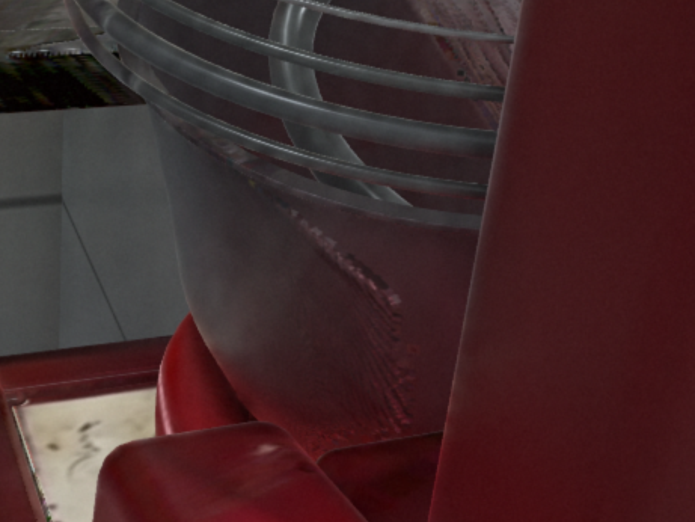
- Which of the surface at 480,472 and the surface at 630,305 is the camera farther from?
= surface at 480,472
- Which object lies further away from the lens, the surface at 103,183 or the surface at 229,23?
= surface at 103,183
- Along the viewing direction, how far away is the surface at 519,219 in mm? Digits only.
= 349
- Determine whether the surface at 260,310 or the surface at 207,491 is closer to the camera.
= surface at 207,491
- How far is the surface at 480,472 away from the surface at 207,491 in mm? Digits only.
= 89
